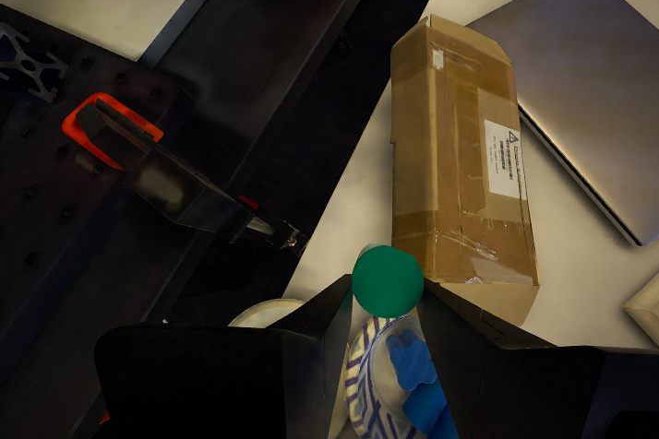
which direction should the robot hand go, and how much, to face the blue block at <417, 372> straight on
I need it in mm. Right 41 millimetres; down 120 millimetres.
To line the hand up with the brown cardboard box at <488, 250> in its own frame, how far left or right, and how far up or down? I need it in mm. Right 97 millimetres; down 12 millimetres.
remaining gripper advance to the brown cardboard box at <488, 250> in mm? 84 millimetres.
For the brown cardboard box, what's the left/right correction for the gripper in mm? Right 97 millimetres.
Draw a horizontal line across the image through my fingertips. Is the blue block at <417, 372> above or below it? Below.
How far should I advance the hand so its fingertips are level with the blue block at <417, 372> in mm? 67 millimetres.
